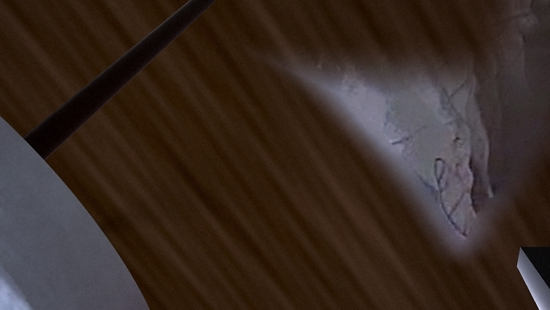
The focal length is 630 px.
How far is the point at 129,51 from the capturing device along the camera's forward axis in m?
0.649

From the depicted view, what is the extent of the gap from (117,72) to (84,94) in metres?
0.061

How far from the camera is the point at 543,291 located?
0.246 feet

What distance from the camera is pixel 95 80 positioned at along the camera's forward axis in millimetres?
579

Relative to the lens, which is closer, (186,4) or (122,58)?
(122,58)

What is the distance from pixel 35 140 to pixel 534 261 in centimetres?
45.1

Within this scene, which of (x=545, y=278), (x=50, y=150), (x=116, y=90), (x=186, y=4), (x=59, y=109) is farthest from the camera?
(x=186, y=4)

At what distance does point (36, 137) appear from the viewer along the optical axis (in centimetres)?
47.8

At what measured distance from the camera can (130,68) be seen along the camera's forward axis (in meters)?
0.624

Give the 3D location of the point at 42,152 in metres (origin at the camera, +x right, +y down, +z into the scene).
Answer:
(-0.176, -0.002, 0.475)

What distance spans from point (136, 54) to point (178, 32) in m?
0.114

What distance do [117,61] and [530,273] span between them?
587 mm

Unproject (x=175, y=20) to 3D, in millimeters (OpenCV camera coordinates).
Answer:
(-120, -162, 753)

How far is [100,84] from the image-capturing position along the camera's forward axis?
0.573 meters

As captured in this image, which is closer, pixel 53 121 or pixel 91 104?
pixel 53 121

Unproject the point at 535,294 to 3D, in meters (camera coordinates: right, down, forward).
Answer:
(0.032, 0.017, 0.077)

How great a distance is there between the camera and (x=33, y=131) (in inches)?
19.20

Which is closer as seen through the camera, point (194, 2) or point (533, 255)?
point (533, 255)

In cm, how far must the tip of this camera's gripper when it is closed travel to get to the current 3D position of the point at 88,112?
47.2

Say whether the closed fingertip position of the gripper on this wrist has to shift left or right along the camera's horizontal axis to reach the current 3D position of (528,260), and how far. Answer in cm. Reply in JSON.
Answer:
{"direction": "right", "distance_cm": 3.8}

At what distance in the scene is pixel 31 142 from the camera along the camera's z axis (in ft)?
1.547

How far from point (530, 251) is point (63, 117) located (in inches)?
18.86

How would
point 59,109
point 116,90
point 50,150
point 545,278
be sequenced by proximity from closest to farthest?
point 545,278, point 50,150, point 59,109, point 116,90

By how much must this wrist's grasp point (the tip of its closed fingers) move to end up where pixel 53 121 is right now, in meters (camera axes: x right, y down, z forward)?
(-0.172, -0.043, 0.403)

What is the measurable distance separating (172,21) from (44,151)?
1.035 feet

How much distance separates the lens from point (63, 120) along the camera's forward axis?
1.669 ft

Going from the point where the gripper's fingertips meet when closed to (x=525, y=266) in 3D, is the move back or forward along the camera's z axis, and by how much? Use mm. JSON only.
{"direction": "back", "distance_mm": 19}
